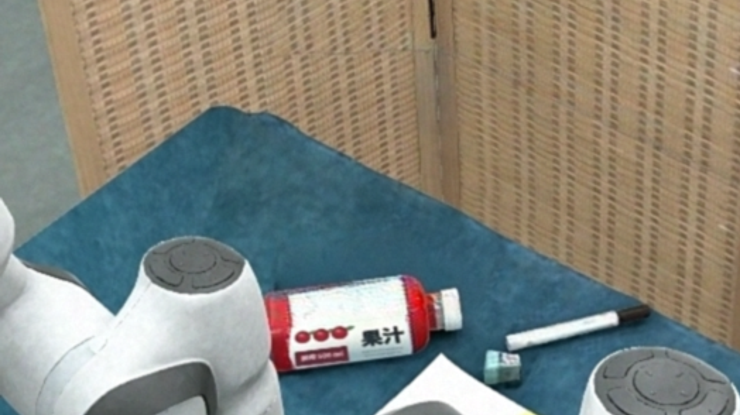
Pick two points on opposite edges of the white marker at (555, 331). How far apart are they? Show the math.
Real size ≈ 10.9 cm
Edges: (507, 343), (617, 317)
Size in the image = √((617 - 507)² + (343 - 317)²) = 113 px
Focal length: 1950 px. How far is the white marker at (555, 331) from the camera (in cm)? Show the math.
Depth = focal length × real size / size in the image = 1950 × 10.9 / 113 = 188.1 cm
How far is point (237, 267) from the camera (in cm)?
134.8
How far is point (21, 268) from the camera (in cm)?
135.5
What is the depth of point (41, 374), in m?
1.331
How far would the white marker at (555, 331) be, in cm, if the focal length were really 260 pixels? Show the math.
Depth = focal length × real size / size in the image = 260 × 10.9 / 113 = 25.1 cm
